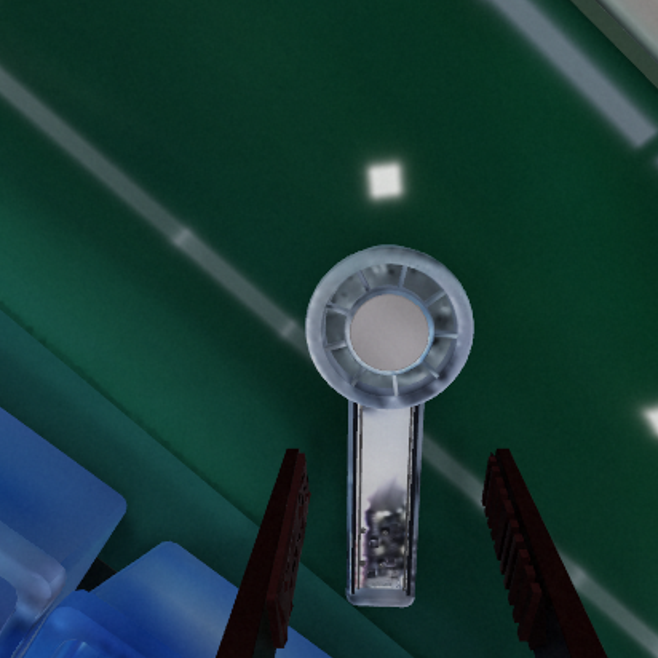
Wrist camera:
### Which is closer: point 353,285, point 230,657?
Point 230,657

### Which is closer: point 380,278, point 547,602?
Point 547,602

### Which is closer: point 269,558, point 436,317?
Point 269,558

